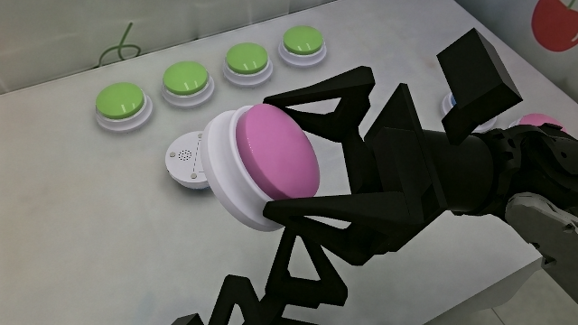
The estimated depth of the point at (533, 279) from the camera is 50.5in.
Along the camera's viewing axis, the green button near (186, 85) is 25.4in out.
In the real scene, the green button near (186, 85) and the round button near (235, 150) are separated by 17.4in, point to point.
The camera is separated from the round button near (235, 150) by 9.5in.
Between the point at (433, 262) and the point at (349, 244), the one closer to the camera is the point at (349, 244).
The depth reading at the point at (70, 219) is 21.7in.
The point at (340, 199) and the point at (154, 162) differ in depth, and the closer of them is the point at (340, 199).
